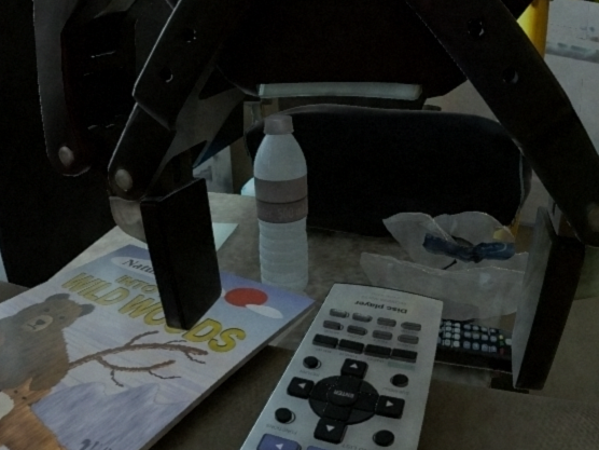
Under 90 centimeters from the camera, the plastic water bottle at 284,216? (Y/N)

Y

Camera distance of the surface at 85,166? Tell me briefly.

Close to 10.7 centimeters.

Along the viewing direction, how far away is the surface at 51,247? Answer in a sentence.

The camera is 36.2 centimeters from the surface at 51,247.

